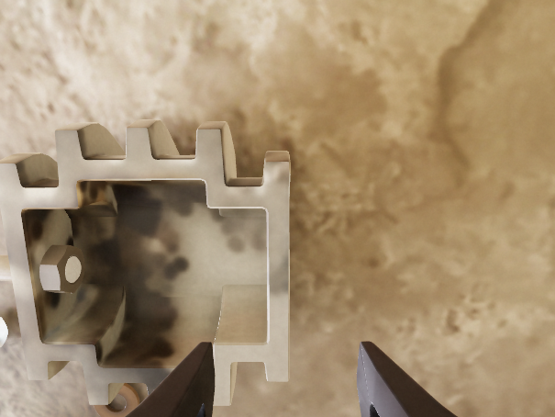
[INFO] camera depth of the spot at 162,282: 6.8 inches
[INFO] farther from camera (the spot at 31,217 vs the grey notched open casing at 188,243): the grey notched open casing at 188,243
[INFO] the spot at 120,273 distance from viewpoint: 6.8 inches
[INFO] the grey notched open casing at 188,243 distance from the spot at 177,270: 0.5 inches
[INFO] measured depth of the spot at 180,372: 3.3 inches
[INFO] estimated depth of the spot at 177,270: 6.8 inches
